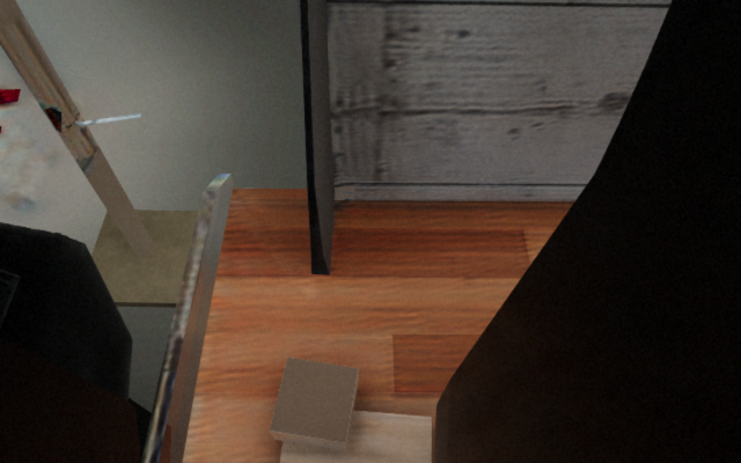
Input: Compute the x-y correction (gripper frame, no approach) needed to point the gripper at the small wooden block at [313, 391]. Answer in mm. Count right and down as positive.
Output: [-7, 48]
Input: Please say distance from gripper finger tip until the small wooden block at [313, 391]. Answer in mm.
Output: 111
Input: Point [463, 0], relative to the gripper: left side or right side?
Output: right
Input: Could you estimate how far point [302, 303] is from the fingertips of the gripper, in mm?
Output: 161
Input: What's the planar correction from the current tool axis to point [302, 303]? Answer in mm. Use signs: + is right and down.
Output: [-18, 33]
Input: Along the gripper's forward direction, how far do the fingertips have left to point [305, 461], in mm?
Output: 93
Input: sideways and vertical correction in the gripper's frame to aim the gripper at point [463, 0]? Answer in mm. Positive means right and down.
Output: [50, -99]
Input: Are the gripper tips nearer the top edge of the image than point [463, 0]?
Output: Nope.
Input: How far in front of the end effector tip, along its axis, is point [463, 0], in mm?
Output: 118
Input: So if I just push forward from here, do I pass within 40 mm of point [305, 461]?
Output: Nope.
